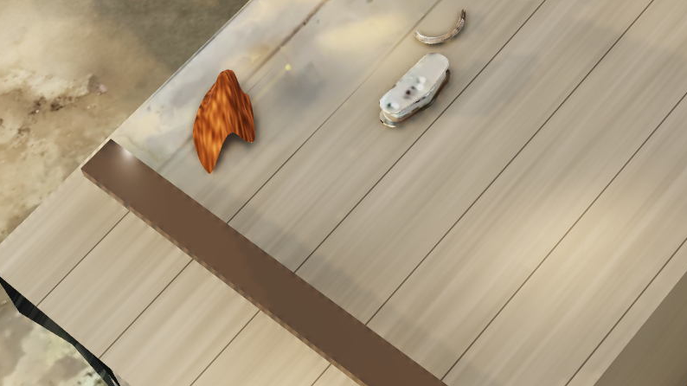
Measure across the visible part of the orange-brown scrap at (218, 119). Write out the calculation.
True span ≈ 9.6 cm
Endpoints: (193, 139), (249, 97)
Span in the image = √((249 - 193)² + (139 - 97)²) = 70 px
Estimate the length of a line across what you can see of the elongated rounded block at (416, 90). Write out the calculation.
True span ≈ 12.1 cm
Endpoints: (383, 123), (448, 60)
Span in the image = √((448 - 383)² + (123 - 60)²) = 91 px
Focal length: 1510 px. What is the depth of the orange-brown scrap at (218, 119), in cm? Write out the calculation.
Depth = focal length · true span / span in the image = 1510 · 9.6 / 70 = 207.1 cm
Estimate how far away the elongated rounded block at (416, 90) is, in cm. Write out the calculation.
Depth = focal length · true span / span in the image = 1510 · 12.1 / 91 = 200.8 cm
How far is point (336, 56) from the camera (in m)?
2.103
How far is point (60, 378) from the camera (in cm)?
254.9
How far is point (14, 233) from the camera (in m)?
2.042
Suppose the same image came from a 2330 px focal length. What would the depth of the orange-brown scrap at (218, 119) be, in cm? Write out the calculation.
Depth = focal length · true span / span in the image = 2330 · 9.6 / 70 = 319.5 cm
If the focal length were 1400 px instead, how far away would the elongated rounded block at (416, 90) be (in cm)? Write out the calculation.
Depth = focal length · true span / span in the image = 1400 · 12.1 / 91 = 186.2 cm
